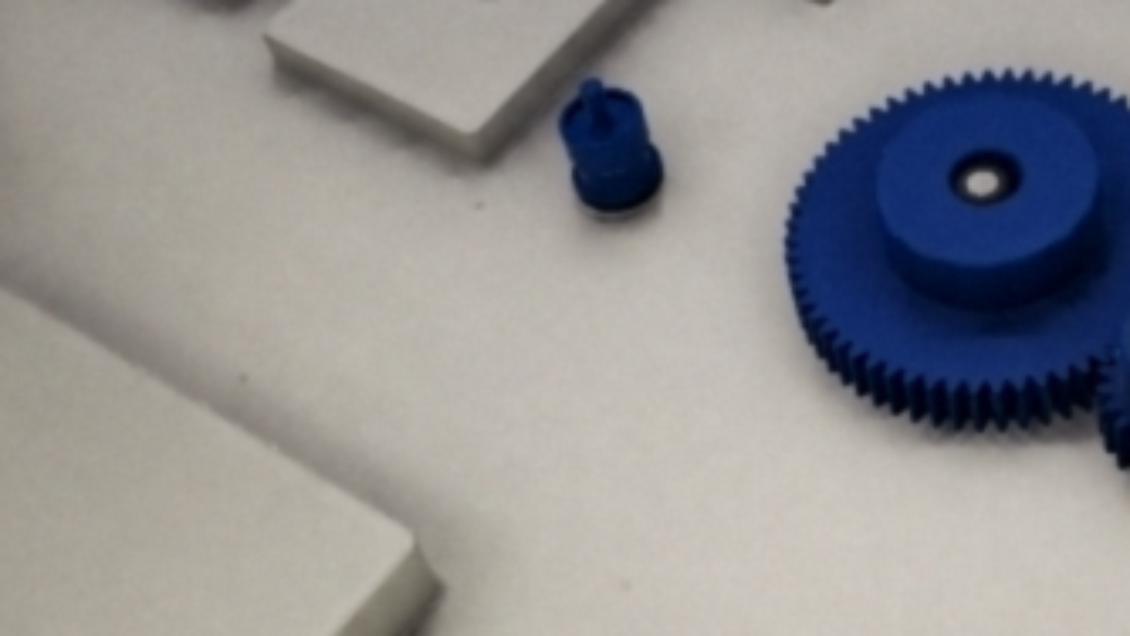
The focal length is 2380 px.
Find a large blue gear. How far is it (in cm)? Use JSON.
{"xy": [1026, 336], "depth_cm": 34.0}
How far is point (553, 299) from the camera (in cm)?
37.1
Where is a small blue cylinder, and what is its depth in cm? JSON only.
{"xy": [620, 167], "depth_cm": 37.3}
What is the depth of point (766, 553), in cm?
33.7
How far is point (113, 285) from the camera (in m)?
0.39
